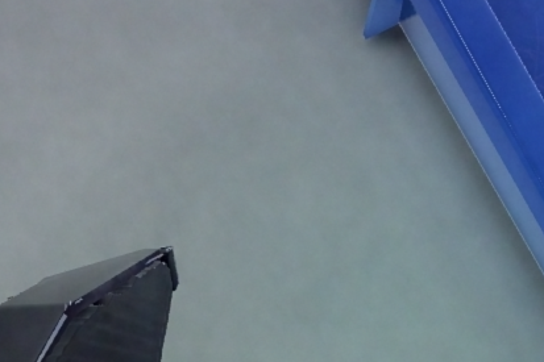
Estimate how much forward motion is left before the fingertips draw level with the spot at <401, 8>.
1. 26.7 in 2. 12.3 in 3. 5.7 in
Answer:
3
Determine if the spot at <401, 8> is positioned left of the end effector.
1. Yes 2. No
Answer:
1
